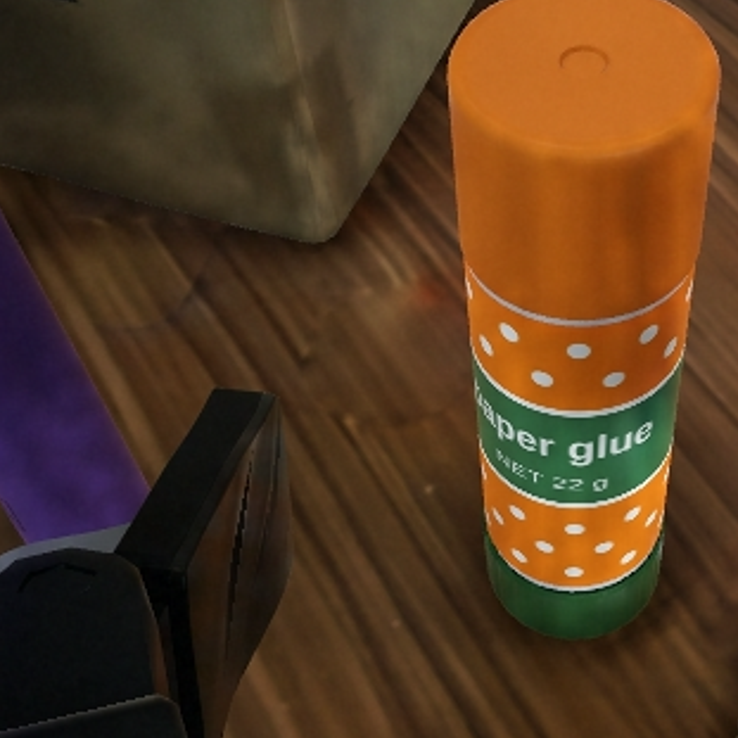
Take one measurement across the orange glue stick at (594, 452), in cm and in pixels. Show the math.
Real size ≈ 2.5 cm
Edges: (479, 450), (671, 454)
Apparent size = sqrt((671 - 479)^2 + (454 - 450)^2) = 192 px
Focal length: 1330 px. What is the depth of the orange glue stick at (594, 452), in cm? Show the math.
Depth = focal length * real size / apparent size = 1330 * 2.5 / 192 = 17.3 cm
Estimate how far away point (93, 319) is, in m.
0.244
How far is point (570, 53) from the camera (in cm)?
13.2
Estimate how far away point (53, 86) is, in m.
0.236
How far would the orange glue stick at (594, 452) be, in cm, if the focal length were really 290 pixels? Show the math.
Depth = focal length * real size / apparent size = 290 * 2.5 / 192 = 3.8 cm
